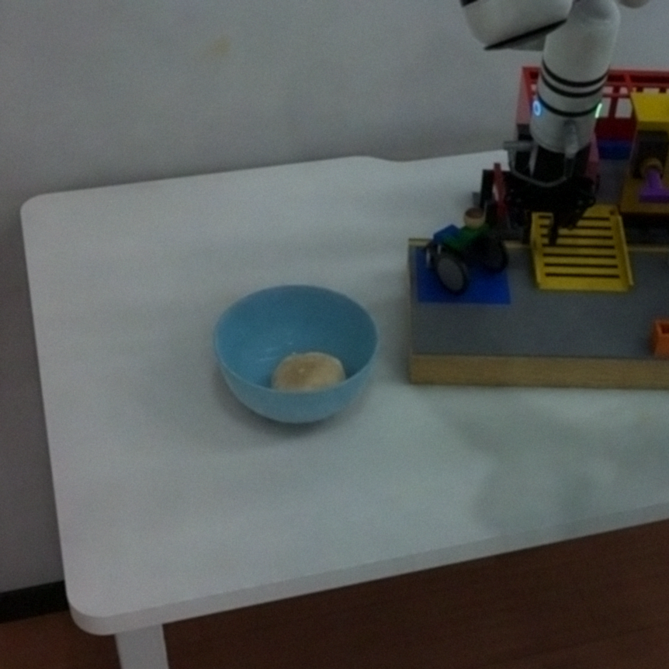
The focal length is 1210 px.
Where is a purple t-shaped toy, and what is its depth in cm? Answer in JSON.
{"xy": [644, 195], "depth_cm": 118.8}
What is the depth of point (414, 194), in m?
1.398
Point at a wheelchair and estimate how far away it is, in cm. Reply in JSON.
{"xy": [451, 252], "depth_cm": 117.0}
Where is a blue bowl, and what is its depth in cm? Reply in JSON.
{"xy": [344, 326], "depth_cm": 115.3}
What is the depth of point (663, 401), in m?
1.163
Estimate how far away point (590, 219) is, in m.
1.271
